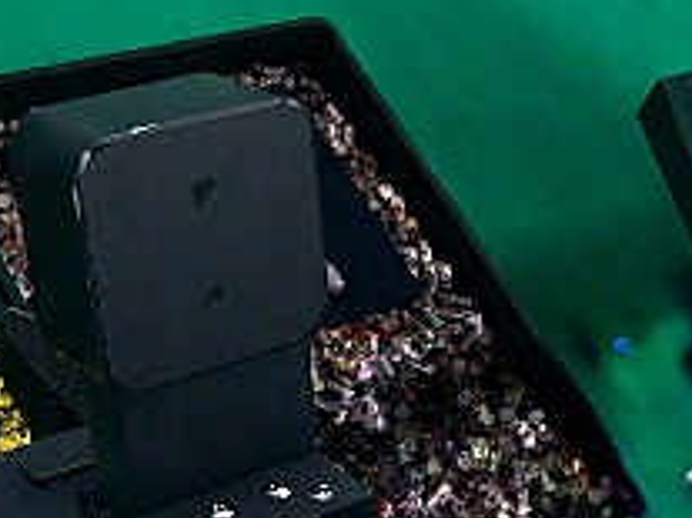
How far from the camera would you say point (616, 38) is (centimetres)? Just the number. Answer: 74.1
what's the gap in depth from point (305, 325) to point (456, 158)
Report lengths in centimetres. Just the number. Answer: 37.7
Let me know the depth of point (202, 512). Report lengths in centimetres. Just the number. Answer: 27.7
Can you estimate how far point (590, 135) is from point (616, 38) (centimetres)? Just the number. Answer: 7.2
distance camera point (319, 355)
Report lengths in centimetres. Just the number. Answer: 54.9
